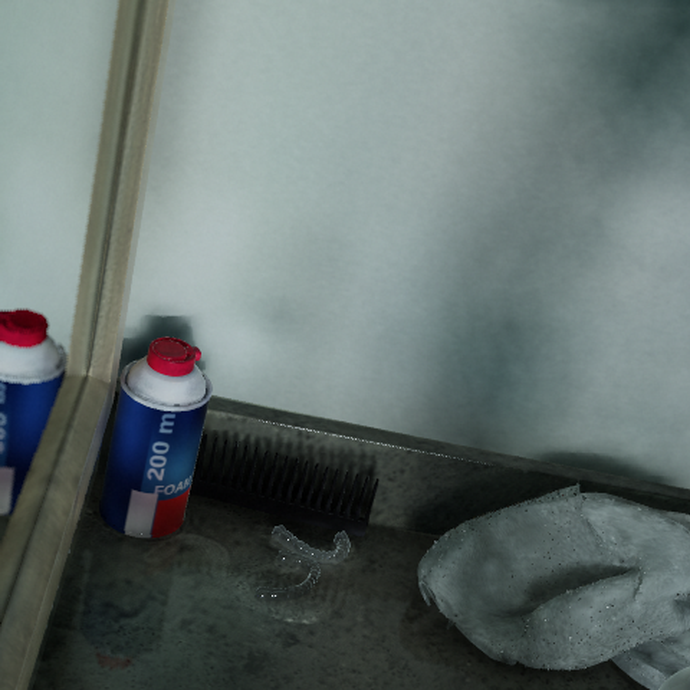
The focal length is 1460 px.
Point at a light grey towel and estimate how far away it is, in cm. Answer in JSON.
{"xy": [628, 559], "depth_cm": 103.7}
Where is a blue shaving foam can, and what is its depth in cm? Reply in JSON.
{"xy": [155, 477], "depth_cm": 104.0}
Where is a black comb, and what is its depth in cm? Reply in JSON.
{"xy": [296, 508], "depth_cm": 111.9}
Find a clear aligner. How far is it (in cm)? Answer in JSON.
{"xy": [273, 595], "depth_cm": 104.1}
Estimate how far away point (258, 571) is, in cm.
106.8
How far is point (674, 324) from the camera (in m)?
1.094
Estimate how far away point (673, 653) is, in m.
1.059
